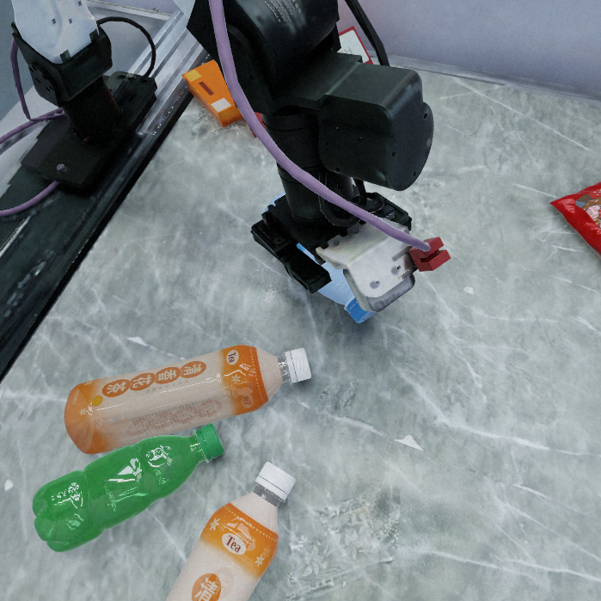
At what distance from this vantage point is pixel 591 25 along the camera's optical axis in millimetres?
574

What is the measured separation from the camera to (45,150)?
2.044 ft

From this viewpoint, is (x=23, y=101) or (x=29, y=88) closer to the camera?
(x=23, y=101)

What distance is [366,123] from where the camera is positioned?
29.0 centimetres

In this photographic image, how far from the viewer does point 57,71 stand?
49.3 cm

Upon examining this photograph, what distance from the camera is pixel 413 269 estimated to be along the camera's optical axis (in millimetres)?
364

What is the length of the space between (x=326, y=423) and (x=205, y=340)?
0.510ft

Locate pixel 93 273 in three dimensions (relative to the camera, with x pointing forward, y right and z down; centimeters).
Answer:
(55.5, -24.4, -3.1)

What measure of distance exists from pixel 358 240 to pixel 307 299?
0.515ft

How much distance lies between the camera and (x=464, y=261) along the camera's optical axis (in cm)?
52.6

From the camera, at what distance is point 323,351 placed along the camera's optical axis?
49.0cm

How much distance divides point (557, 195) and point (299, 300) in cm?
33.0

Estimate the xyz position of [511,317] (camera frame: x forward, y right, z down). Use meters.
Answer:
(0.492, 0.220, 0.018)

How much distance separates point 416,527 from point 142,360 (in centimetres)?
31.4

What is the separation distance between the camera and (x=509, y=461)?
42.9 centimetres

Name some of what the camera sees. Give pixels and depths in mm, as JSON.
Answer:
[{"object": "green bottle cap", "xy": [213, 441], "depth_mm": 420}]

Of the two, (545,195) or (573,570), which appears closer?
(573,570)

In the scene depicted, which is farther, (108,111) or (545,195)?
(108,111)
